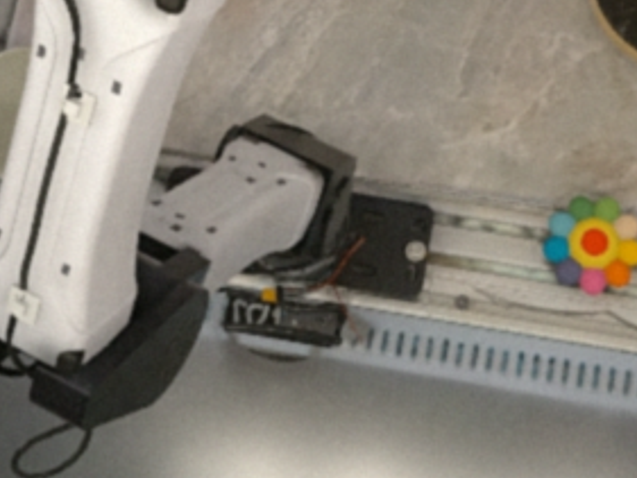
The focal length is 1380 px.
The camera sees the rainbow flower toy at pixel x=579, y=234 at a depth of 98.9 cm.
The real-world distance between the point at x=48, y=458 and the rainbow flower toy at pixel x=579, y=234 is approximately 41.6 cm.
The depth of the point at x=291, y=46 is 105.6 cm.
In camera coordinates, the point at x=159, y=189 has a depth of 105.0 cm.
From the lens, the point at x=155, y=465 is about 101.3 cm away.
